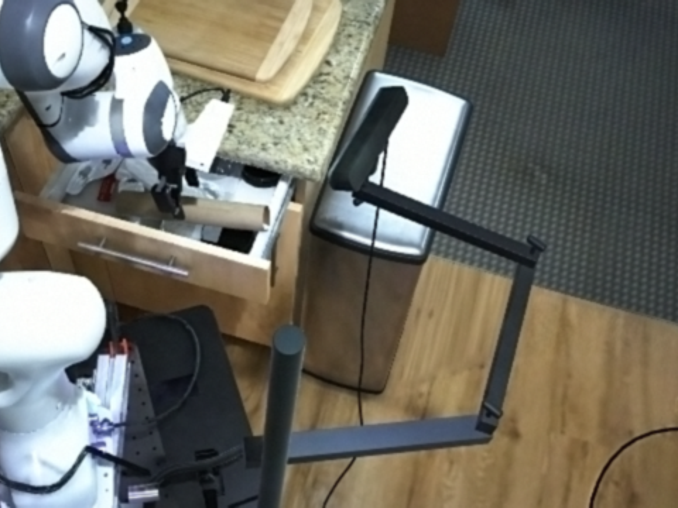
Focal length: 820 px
- How far is the open wooden drawer at pixel 215,265 away from the wooden cutting board at pixel 328,27? Reply in plain English.
- Roughly 0.55 m.
- What depth does the camera see the open wooden drawer at pixel 215,265 at? Reply in plain English.
- It's roughly 1.39 m from the lens.
- Between the brown cardboard tube at pixel 132,205 and the spot at 552,263, which is nearer the lens? Reply in plain English.
- Closer: the brown cardboard tube at pixel 132,205
- Please tell me the depth of the spot at 208,418 as seen from the camera. Reply in plain English.
- About 1.28 m.
- How far into the scene is the wooden cutting board at pixel 328,27, counting from the camera? Reply in plain English.
- Looks like 1.62 m.
- Of the spot at 332,473 and the spot at 653,154, which sits deeper in the scene? Reply in plain English.
- The spot at 653,154 lies farther out.
- Distance from the brown cardboard tube at pixel 132,205 to the spot at 552,263? Reply in plain English.
- ~1.40 m
